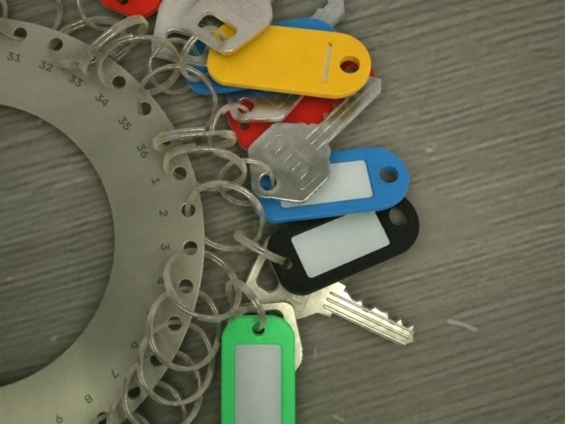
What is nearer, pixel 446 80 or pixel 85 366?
pixel 85 366

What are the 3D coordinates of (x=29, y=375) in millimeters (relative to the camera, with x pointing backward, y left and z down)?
(-182, 78, 51)

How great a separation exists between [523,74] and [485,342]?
0.089 meters

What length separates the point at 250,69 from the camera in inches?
6.96

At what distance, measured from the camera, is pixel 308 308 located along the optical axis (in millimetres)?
182

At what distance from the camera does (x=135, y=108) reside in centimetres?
18.1

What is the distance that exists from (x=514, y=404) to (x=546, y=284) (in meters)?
0.040

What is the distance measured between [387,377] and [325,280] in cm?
3.9

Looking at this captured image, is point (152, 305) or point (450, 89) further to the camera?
point (450, 89)

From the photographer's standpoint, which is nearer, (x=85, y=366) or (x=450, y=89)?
(x=85, y=366)

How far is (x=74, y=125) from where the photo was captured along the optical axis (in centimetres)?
18.0

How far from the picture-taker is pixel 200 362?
17.4 centimetres

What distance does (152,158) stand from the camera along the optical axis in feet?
0.589

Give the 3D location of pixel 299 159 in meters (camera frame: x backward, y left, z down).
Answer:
(-0.180, -0.005, -0.016)

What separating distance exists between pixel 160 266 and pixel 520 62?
135 millimetres

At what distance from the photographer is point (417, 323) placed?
18.7 centimetres

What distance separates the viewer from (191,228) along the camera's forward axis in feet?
0.583
